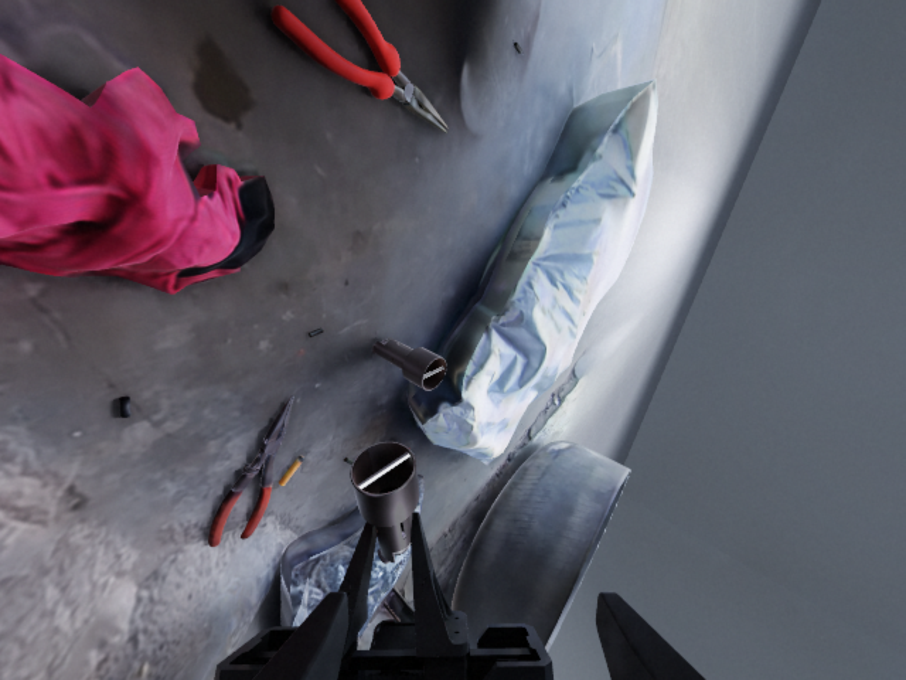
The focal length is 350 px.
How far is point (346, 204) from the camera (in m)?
0.350
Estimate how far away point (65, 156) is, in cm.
16.5
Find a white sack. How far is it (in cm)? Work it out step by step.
Location: (482, 401)
Edges: (445, 447), (656, 94)
Apparent size = sqrt((656 - 445)^2 + (447 - 94)^2) = 411 px
Actual size: about 64.4 cm
Depth = focal length * actual size / apparent size = 350 * 64.4 / 411 = 54.8 cm
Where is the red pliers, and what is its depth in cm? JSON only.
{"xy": [365, 26], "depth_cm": 29.3}
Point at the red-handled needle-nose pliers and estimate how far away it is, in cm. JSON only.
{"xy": [275, 439], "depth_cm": 37.4}
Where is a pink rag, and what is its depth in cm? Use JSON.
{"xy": [60, 167], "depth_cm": 16.2}
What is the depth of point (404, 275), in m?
0.449
